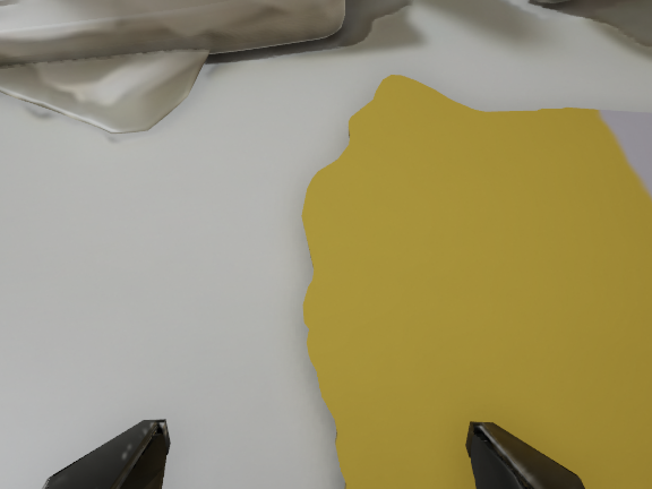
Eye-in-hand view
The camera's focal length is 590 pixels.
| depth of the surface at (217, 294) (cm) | 15.0 |
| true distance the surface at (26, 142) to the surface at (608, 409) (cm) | 17.2 |
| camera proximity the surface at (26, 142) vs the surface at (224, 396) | surface at (224, 396) |
